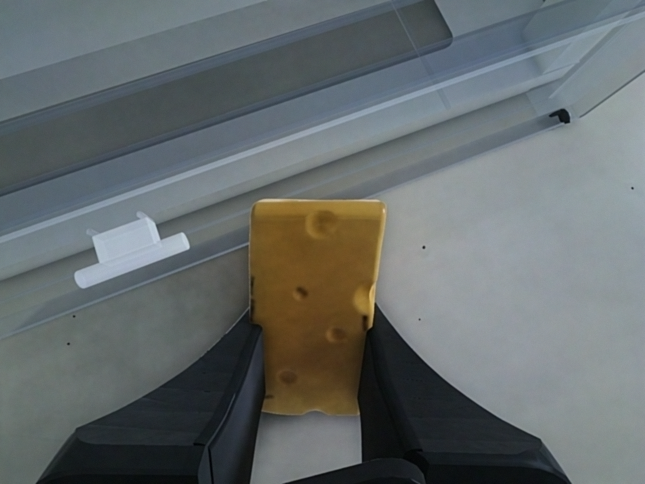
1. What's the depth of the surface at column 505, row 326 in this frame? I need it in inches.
5.5in.
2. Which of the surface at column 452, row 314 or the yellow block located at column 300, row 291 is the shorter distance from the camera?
The yellow block located at column 300, row 291.
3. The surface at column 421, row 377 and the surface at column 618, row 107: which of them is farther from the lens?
The surface at column 618, row 107.
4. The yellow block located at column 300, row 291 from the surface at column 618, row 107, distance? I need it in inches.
6.3in.
